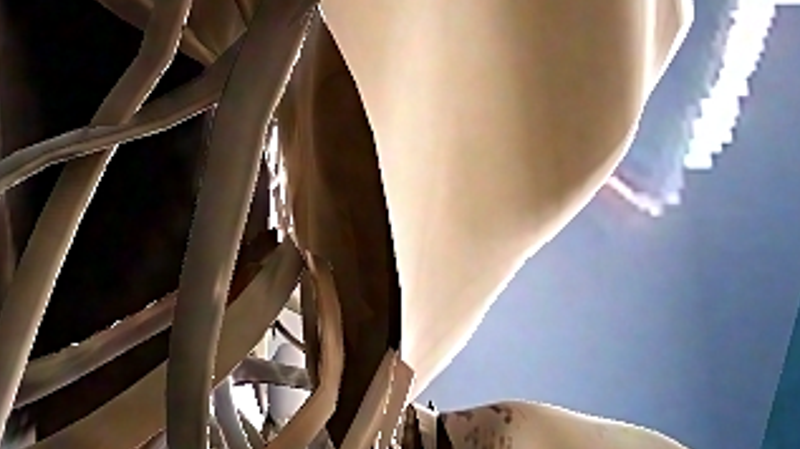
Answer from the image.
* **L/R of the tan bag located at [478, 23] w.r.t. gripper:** right
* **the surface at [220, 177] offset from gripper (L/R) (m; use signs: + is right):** -0.022
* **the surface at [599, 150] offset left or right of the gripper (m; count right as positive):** 0.100
